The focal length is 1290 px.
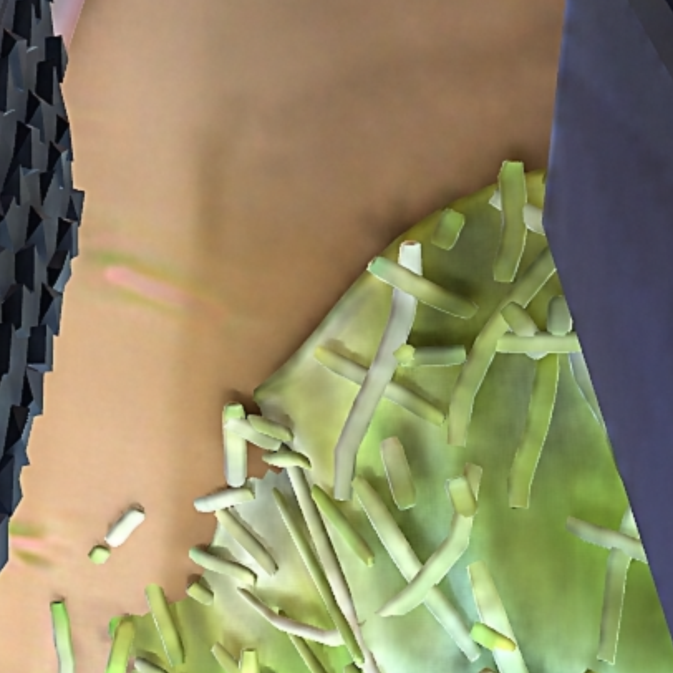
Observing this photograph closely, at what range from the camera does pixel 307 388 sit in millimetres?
153

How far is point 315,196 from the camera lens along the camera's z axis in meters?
0.144

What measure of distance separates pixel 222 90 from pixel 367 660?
6.4 cm

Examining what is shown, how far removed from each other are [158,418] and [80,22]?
0.177 ft

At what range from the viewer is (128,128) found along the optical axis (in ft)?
0.457

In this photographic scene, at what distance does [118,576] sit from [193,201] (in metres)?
0.062

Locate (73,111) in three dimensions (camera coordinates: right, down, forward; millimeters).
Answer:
(-29, -24, 138)

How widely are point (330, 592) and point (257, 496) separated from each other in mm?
22

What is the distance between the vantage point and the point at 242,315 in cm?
15.4

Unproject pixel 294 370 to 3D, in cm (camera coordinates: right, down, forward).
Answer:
(-0.5, 0.4, 15.4)

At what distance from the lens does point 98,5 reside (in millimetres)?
131

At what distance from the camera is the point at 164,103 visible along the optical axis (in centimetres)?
13.8

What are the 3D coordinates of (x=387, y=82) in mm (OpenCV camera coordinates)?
(5, -27, 136)

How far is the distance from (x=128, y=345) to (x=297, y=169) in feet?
0.106

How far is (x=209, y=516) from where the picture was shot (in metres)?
0.174

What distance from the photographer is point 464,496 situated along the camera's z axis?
0.470 feet

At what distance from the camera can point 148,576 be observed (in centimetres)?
18.1
